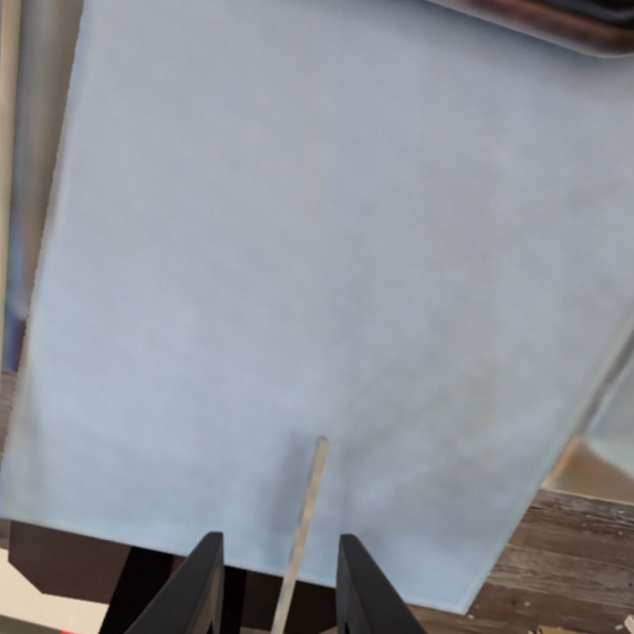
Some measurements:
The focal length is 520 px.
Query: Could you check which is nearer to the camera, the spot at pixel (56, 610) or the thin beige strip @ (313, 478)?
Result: the thin beige strip @ (313, 478)
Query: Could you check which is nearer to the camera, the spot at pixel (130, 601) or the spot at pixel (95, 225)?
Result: the spot at pixel (95, 225)
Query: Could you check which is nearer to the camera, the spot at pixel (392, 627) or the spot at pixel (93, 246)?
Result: the spot at pixel (392, 627)
